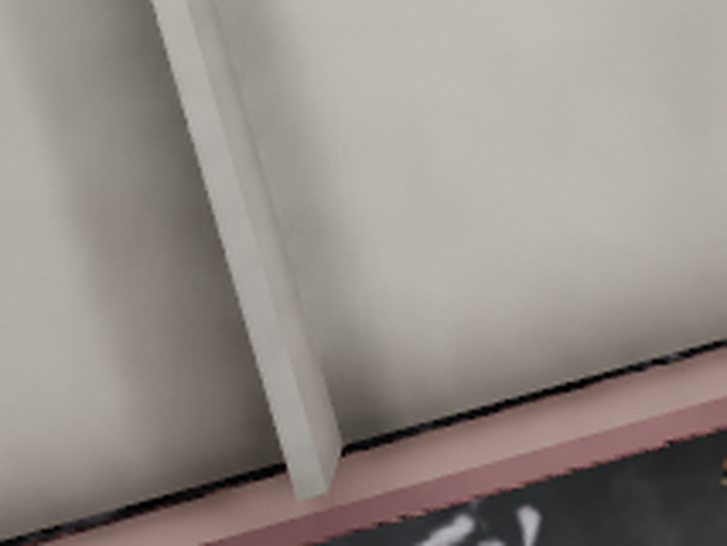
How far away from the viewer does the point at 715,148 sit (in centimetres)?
19.9

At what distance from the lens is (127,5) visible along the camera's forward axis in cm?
20.0

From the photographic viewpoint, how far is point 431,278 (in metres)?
0.201

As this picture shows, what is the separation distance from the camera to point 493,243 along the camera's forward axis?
0.657 feet

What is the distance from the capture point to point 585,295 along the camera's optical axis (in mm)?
200

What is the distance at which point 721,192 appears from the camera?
7.85 inches

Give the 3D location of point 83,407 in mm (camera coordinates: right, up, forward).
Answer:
(-25, -12, 202)

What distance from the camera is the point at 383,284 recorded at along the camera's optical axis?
7.90 inches

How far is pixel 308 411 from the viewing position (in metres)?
0.178

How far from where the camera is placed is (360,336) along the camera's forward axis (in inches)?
7.92
